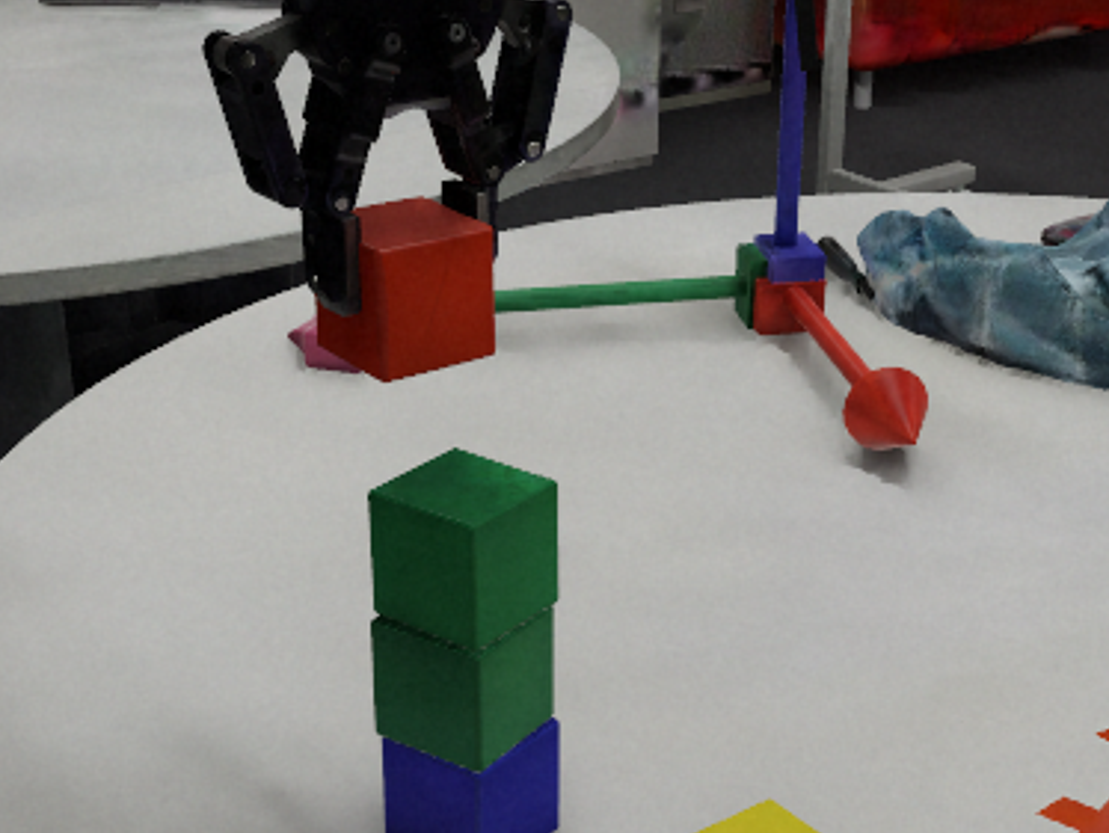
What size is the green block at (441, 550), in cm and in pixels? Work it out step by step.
Real size ≈ 6.7 cm
Edges: (370, 552), (556, 547)
Size in the image = √((556 − 370)² + (552 − 547)²) = 186 px
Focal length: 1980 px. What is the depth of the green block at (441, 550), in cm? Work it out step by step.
Depth = focal length × real size / size in the image = 1980 × 6.7 / 186 = 71.3 cm
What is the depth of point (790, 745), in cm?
83.3
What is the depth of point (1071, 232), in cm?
140.3
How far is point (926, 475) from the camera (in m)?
1.075
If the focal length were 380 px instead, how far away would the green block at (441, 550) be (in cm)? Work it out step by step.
Depth = focal length × real size / size in the image = 380 × 6.7 / 186 = 13.7 cm
